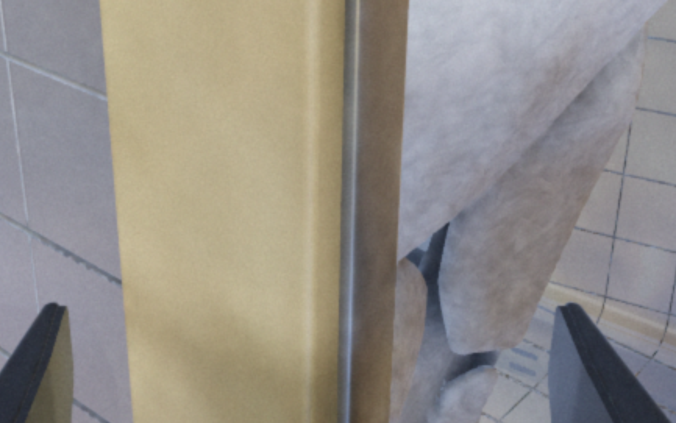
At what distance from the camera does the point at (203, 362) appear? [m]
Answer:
Close to 0.160 metres.
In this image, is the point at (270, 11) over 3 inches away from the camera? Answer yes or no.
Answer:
Yes
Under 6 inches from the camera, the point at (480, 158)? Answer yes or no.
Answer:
No
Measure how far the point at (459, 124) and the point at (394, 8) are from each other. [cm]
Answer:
About 16.3 centimetres apart.
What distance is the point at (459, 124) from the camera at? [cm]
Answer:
It's 29.5 centimetres away.
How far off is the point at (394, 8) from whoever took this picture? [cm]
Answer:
It's about 13.4 centimetres away.
